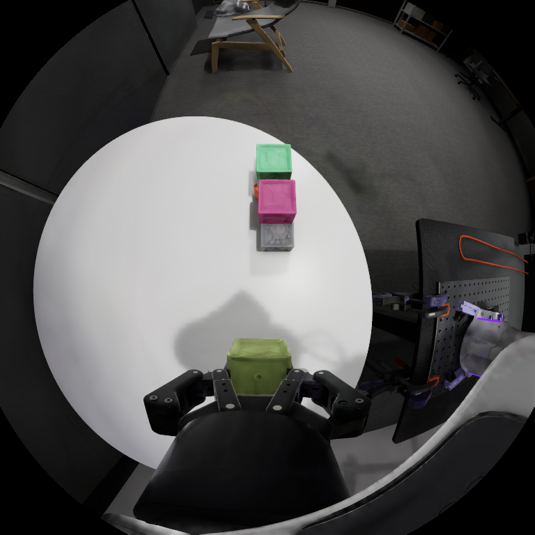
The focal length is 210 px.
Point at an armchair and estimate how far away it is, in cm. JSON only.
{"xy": [251, 46], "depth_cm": 95.3}
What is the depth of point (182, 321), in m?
0.374
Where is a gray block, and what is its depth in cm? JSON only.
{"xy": [272, 233], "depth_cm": 33.4}
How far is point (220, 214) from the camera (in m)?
0.387
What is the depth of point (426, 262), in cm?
36.8
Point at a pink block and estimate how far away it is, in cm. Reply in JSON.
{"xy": [277, 192], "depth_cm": 28.2}
